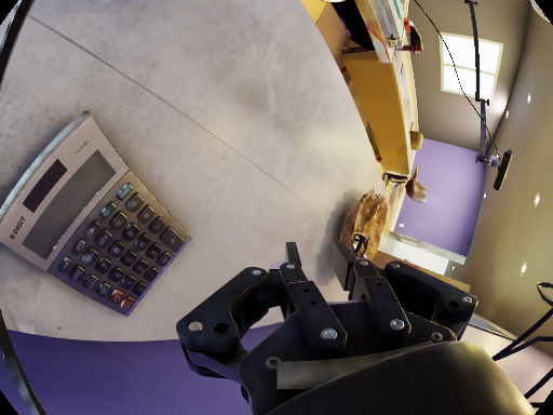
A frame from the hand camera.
Is the yellow furniture located at (369, 84) located more distant from the camera compared to the silver calculator located at (107, 213)?
1. Yes
2. No
Answer: 1
Is the point at (106, 297) located more distant from the camera compared to the point at (149, 25)?
1. No
2. Yes
Answer: 2
Is the point at (241, 205) located more distant from the camera compared to the point at (352, 49)?
1. No
2. Yes
Answer: 1
Is the point at (169, 219) located more distant from the camera compared to the point at (262, 66)?
1. No
2. Yes
Answer: 1
How far into the scene is the point at (342, 246), counting from the camera?
1. 6 inches
2. 11 inches
Answer: 1
How far is the yellow furniture located at (369, 84) from the silver calculator located at (107, 213)?
1. 38 inches
2. 81 inches
3. 174 inches
4. 372 inches
Answer: 2
